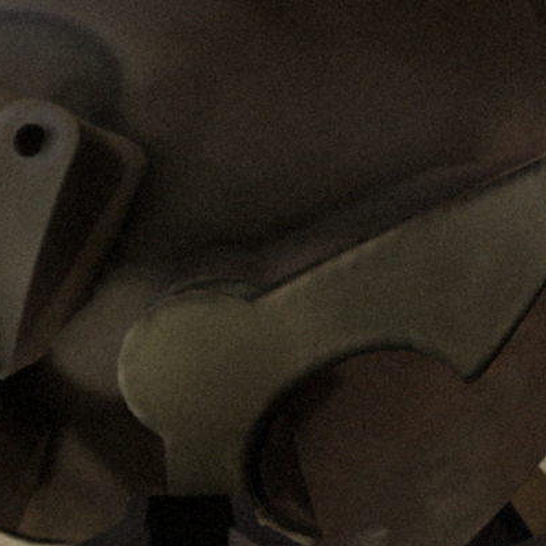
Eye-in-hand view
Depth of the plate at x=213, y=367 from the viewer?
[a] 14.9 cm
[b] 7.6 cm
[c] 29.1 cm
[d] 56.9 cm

b

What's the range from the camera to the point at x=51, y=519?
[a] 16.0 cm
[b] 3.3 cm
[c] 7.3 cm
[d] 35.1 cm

a

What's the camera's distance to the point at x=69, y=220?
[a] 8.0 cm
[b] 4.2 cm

a

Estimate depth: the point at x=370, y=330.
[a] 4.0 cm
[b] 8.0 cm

b

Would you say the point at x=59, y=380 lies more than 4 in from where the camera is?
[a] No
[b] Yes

b

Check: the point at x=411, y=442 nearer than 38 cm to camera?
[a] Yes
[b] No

a

